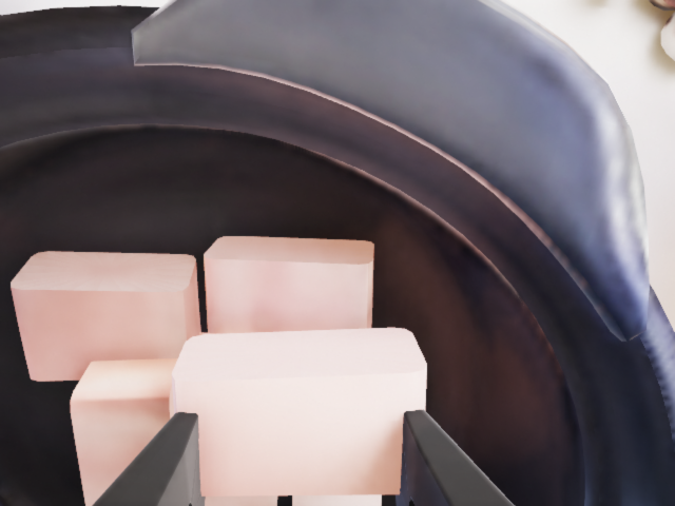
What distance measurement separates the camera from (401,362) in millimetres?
102

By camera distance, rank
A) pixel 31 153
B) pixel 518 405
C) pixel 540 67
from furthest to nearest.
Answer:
pixel 518 405, pixel 31 153, pixel 540 67

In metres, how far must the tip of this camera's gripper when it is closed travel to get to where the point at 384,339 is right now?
0.02

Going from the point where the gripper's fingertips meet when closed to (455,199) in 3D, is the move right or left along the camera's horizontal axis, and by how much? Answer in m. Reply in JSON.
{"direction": "right", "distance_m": 0.024}

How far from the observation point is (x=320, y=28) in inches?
3.20

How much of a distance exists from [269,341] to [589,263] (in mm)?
52

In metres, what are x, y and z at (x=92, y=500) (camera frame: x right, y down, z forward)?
(-0.054, 0.054, 0.143)

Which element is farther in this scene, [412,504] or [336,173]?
[336,173]

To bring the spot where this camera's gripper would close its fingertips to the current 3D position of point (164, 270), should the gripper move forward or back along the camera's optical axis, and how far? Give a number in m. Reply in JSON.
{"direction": "forward", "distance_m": 0.047}

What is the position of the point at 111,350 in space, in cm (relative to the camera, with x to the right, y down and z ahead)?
(-5.2, 2.3, 15.1)

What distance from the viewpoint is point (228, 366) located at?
101 mm

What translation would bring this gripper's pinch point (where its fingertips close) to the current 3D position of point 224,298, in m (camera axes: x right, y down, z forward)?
(-0.020, -0.019, 0.044)

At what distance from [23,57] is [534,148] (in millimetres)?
68

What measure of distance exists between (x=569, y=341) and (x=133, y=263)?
10.0 centimetres

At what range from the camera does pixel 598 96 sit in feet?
0.28

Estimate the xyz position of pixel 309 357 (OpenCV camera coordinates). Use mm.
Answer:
(-4, 17, 104)

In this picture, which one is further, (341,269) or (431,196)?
(341,269)

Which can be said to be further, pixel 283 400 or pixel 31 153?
pixel 31 153

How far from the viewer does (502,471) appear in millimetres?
162

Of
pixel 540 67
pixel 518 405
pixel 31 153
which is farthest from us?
pixel 518 405

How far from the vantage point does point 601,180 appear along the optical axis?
0.296 ft

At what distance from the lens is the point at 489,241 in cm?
10.5

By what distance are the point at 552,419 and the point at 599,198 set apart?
65mm

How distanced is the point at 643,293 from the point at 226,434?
6.6cm

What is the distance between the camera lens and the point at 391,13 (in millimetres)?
81

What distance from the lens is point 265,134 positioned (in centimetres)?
9.9
